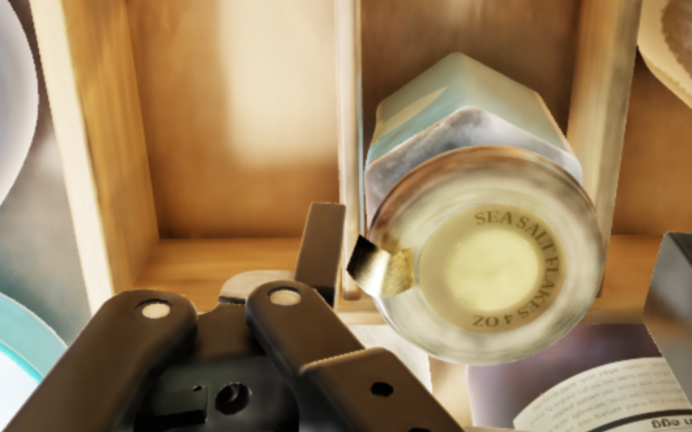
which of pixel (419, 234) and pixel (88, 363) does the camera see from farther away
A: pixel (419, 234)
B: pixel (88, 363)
A
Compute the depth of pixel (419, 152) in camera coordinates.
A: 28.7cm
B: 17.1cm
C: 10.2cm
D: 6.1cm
B
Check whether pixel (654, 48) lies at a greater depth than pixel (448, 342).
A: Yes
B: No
A
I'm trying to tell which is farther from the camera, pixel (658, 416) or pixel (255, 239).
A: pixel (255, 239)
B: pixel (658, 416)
A
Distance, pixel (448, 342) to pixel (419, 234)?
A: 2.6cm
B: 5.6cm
A
